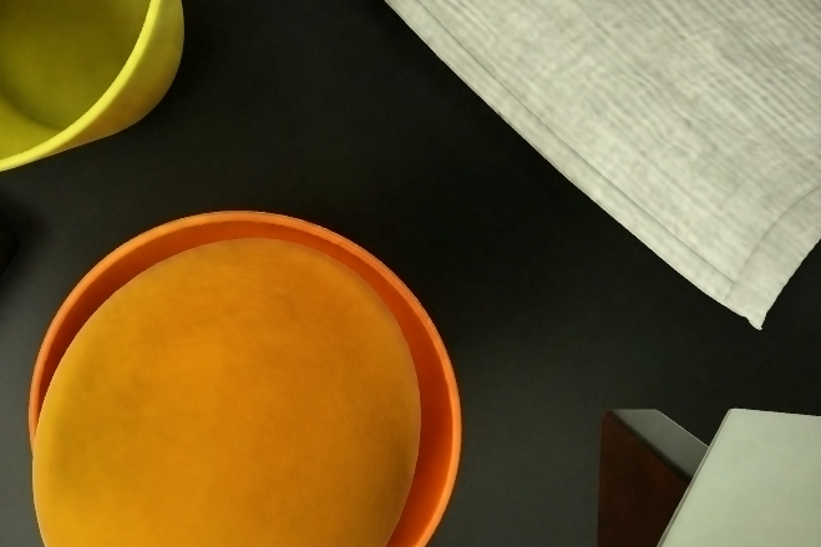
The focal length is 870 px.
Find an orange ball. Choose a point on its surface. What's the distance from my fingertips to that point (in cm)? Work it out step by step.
Where the fingertips would meet: at (292, 459), depth ≈ 12.1 cm
Orange ball: at (183, 395), depth ≈ 12.0 cm
Forward = object depth − fingertip depth = 12.0 − 12.1 = -0.1 cm
Right of the fingertips ≈ -1.5 cm
Down from the fingertips ≈ -0.9 cm
Distance = √(forward² + right² + down²) = √((-0.1)² + (-1.5)² + (-0.9)²) = 1.8 cm
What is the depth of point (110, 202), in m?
0.232
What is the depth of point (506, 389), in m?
0.240
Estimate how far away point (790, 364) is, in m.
0.239
